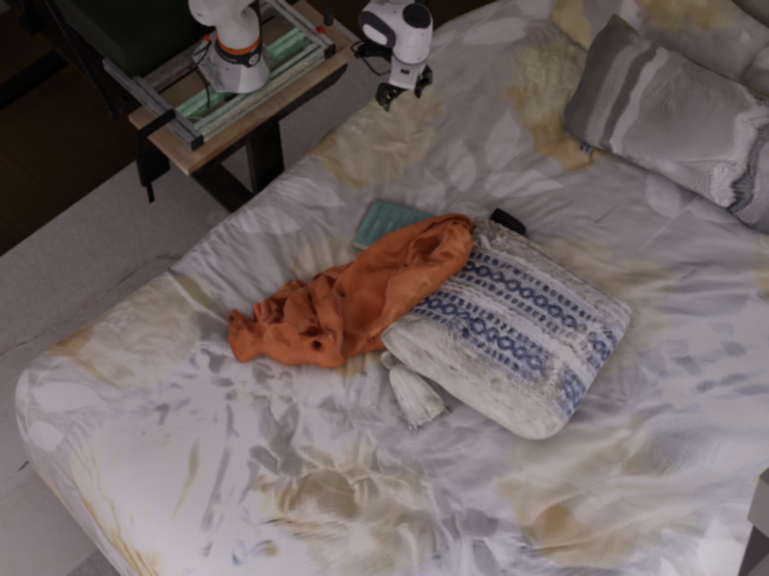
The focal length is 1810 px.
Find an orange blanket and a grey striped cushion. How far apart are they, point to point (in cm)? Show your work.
Orange blanket: at (298, 330), depth ≈ 442.7 cm
Grey striped cushion: at (691, 103), depth ≈ 466.0 cm
Difference across the image ≈ 115.8 cm
Depth difference = 466.0 − 442.7 = 23.3 cm
Distance = √(difference across the image² + depth difference²) = √(115.8² + 23.3²) = 118.1 cm
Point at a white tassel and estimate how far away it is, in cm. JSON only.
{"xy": [421, 402], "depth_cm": 438.7}
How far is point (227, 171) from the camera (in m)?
5.54
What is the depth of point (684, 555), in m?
4.18
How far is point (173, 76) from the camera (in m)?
4.92
